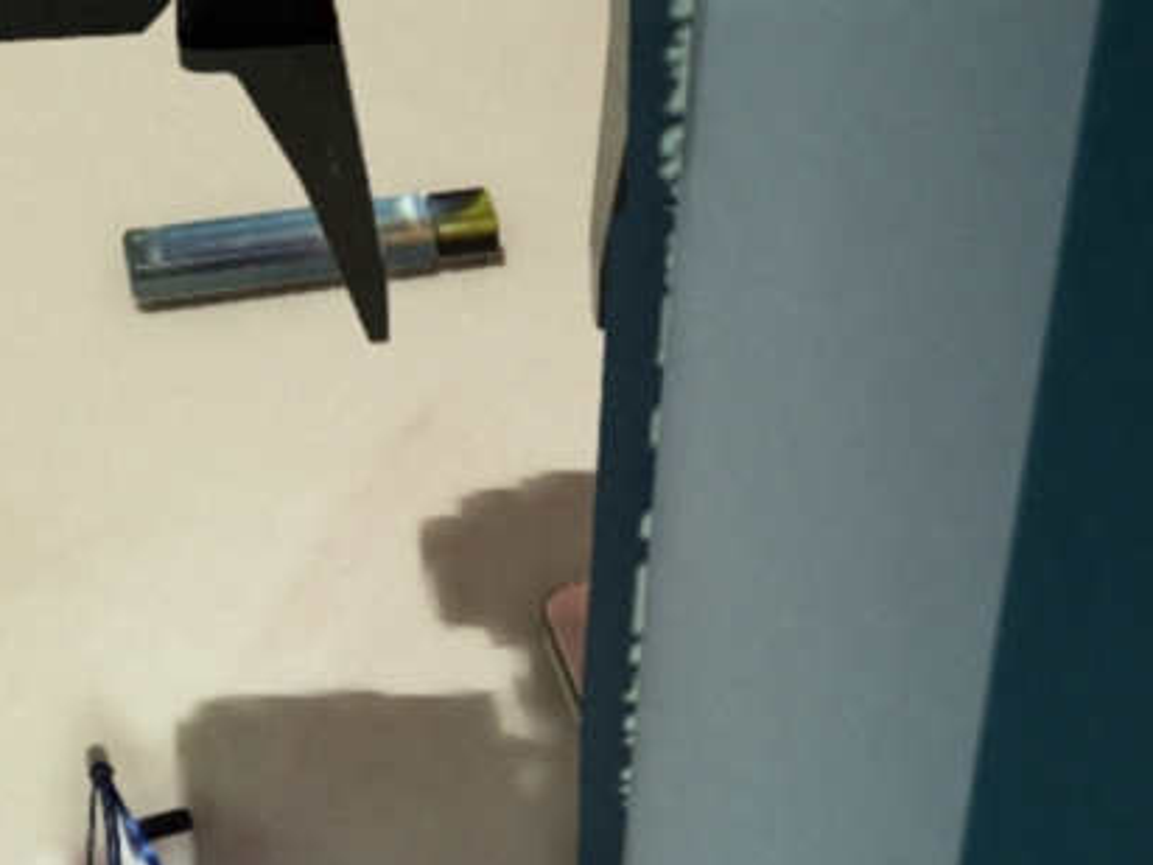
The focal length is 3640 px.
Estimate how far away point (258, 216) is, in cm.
87.8
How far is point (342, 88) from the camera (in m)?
0.654
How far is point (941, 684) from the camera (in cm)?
39.6
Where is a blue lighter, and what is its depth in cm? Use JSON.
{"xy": [166, 272], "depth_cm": 86.6}
